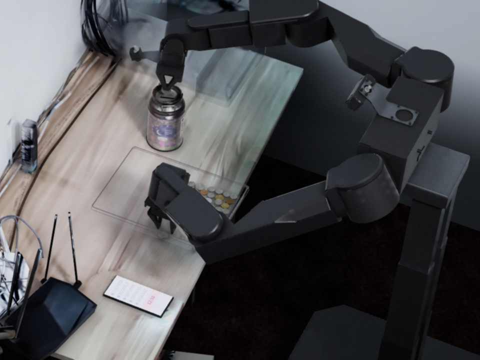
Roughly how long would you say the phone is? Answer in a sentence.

The maximum extent of the phone is roughly 0.15 meters.

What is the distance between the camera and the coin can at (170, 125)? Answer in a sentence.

The coin can at (170, 125) sits 4.65 meters from the camera.

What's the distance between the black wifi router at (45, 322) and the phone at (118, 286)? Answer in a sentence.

The segment joining the black wifi router at (45, 322) and the phone at (118, 286) has a length of 0.23 meters.

